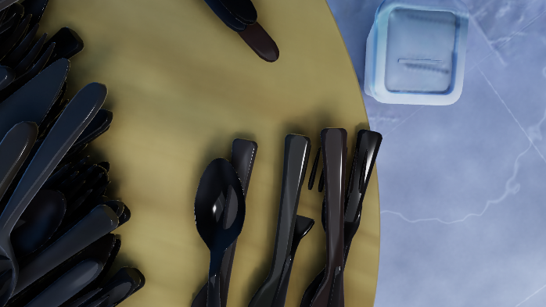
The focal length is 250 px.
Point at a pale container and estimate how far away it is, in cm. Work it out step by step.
Pixel: (410, 62)
Edges: (366, 47), (465, 53)
Size in the image = sqrt((465 - 366)^2 + (53 - 47)^2) = 99 px
True size: about 25.8 cm
Depth = focal length * true size / size in the image = 250 * 25.8 / 99 = 65.2 cm
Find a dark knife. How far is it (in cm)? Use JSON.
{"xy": [330, 155], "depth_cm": 12.4}
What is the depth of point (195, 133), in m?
0.134
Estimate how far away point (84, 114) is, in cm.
11.0
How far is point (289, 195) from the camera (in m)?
0.130
